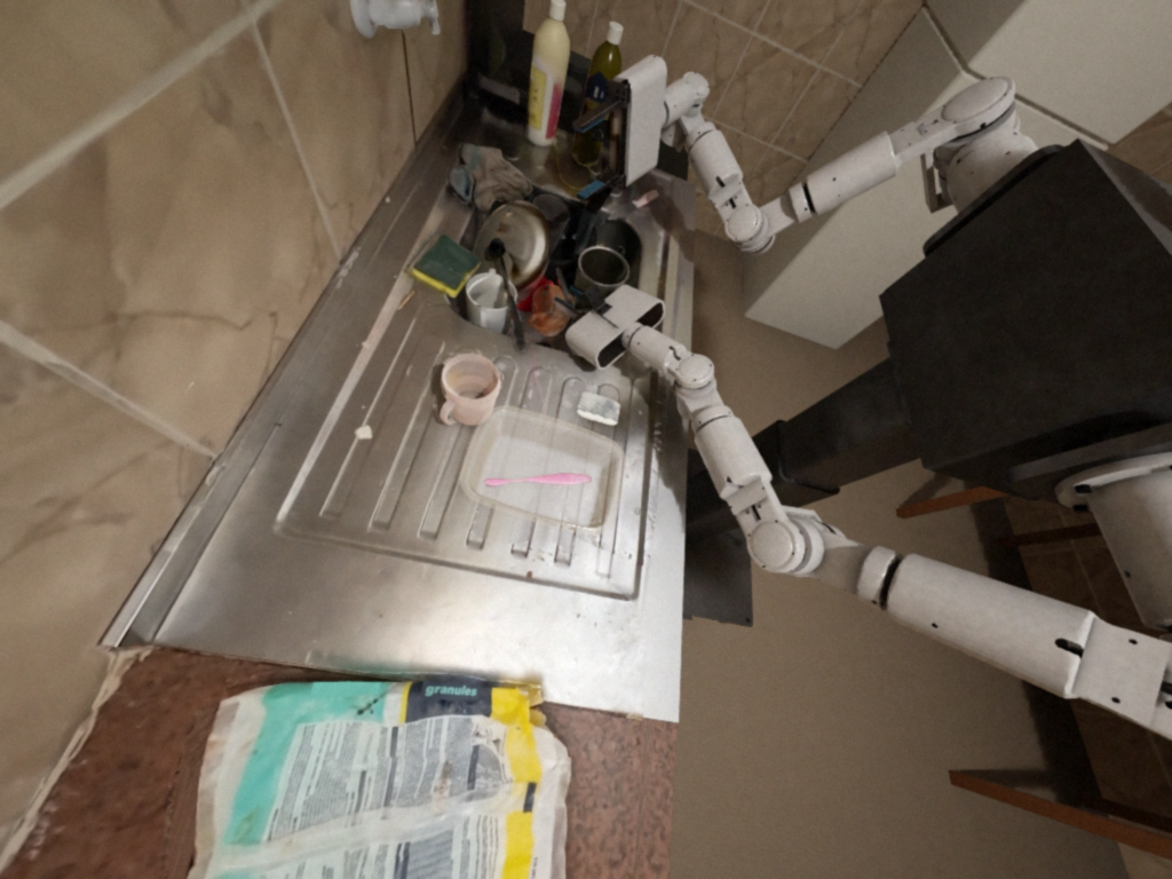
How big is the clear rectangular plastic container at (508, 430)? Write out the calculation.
Real size: about 22.7 cm
Opposite edges: (469, 445), (621, 495)
Size in the image = sqrt((621 - 469)^2 + (495 - 445)^2) = 160 px
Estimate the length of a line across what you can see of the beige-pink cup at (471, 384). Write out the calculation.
Real size: about 11.2 cm
Opposite edges: (470, 425), (472, 353)
Size in the image = sqrt((472 - 470)^2 + (425 - 353)^2) = 72 px
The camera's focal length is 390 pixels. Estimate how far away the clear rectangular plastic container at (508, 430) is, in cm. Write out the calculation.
Depth = focal length * real size / size in the image = 390 * 22.7 / 160 = 55.3 cm
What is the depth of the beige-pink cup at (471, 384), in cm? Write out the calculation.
Depth = focal length * real size / size in the image = 390 * 11.2 / 72 = 60.7 cm
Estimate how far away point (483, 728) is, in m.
0.440
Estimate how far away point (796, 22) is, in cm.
165.3
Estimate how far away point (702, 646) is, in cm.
143.6
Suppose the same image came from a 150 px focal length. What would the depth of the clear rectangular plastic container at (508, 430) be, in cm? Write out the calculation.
Depth = focal length * real size / size in the image = 150 * 22.7 / 160 = 21.3 cm
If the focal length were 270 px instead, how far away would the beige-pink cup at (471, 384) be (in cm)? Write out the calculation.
Depth = focal length * real size / size in the image = 270 * 11.2 / 72 = 42.0 cm
